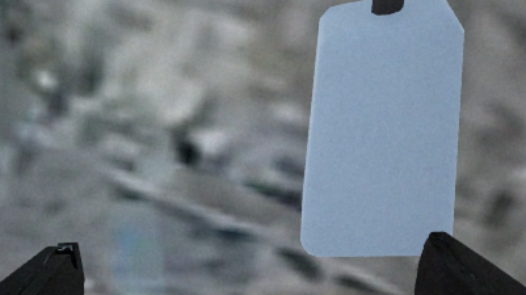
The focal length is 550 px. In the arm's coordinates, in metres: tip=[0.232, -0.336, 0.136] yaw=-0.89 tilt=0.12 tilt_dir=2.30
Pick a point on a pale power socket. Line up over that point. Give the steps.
Pale power socket: pixel (408, 193)
Going straight down, the gripper lands at: (273, 96)
Gap right in the image: about 0.032 m
Gap up in the image: about -0.008 m
Image right, in the arm's axes = (cos(yaw), sin(yaw)) = (cos(-0.89), sin(-0.89)) = (0.629, -0.777)
Image up, in the arm's axes = (-sin(yaw), cos(yaw)) = (0.777, 0.629)
Move = gap right * image right + gap up * image up = 0.032 * (0.629, -0.777) + (-0.008) * (0.777, 0.629) = (0.014, -0.030) m
Target = tip + move = (0.232, -0.336) + (0.014, -0.030) = (0.246, -0.366) m
Length of the move = sqrt(0.014^2 + (-0.030)^2) = 0.033 m
Lined up to begin with (within 0.02 m)? 0.033 >= 0.02, so no
